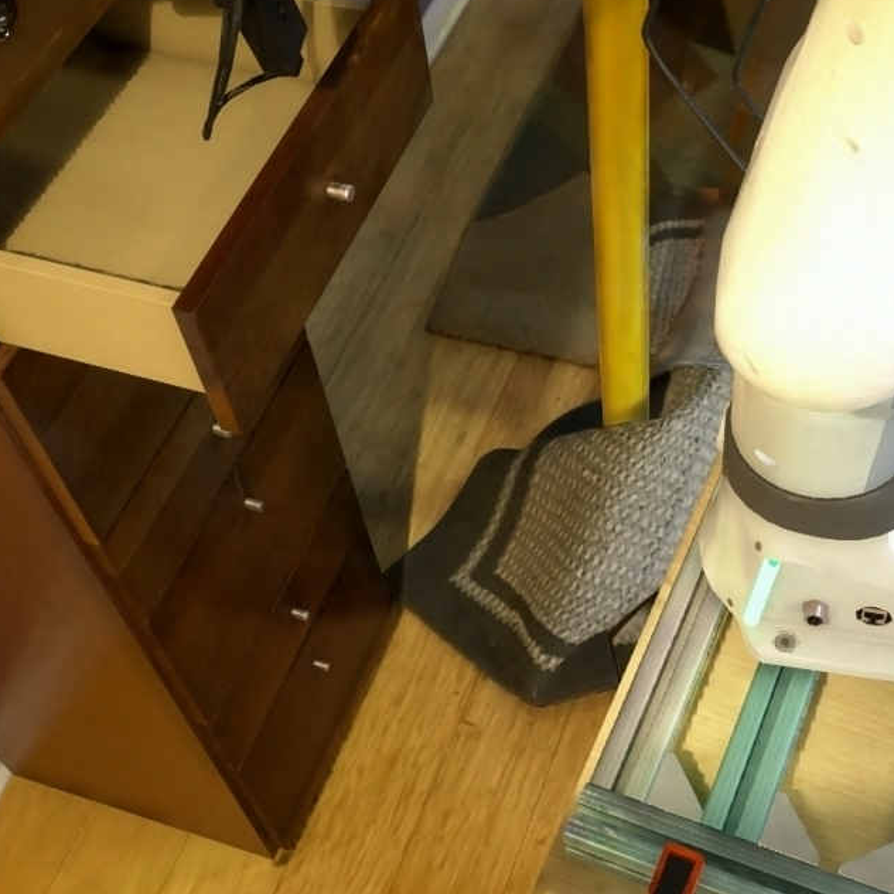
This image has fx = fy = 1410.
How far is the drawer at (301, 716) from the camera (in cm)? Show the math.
Physical size ≈ 35.3 cm
Opposite edges: (256, 814), (376, 557)
Size in pixels = √((376 − 256)² + (814 − 557)²) = 284 px
Depth = focal length × physical size ÷ size in pixels = 1410 × 35.3 ÷ 284 = 175.3 cm
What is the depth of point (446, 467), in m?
2.112
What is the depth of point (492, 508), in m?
2.001
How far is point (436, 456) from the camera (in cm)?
212.5
